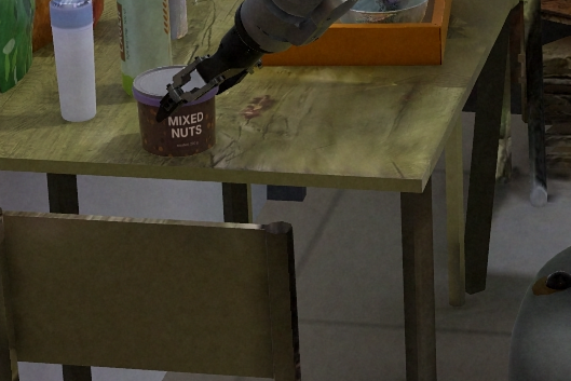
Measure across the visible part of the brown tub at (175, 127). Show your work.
Actual size ~ 9.1 cm
Edges: (139, 130), (215, 125)
Size in pixels = sqrt((215 - 139)**2 + (130 - 125)**2) = 76 px
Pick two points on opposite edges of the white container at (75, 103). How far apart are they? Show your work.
Actual size ~ 4.6 cm
Edges: (57, 75), (94, 72)
Size in pixels = sqrt((94 - 57)**2 + (75 - 72)**2) = 37 px
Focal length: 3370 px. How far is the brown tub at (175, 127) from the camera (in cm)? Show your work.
Distance = focal length * actual size / size in pixels = 3370 * 9.1 / 76 = 403.5 cm
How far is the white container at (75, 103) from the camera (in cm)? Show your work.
Distance = focal length * actual size / size in pixels = 3370 * 4.6 / 37 = 419.0 cm
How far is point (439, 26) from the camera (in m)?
4.190
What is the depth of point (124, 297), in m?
3.602
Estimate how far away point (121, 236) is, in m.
3.568
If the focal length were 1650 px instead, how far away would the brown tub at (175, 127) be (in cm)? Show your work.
Distance = focal length * actual size / size in pixels = 1650 * 9.1 / 76 = 197.6 cm
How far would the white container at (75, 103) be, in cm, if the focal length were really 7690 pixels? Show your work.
Distance = focal length * actual size / size in pixels = 7690 * 4.6 / 37 = 956.1 cm
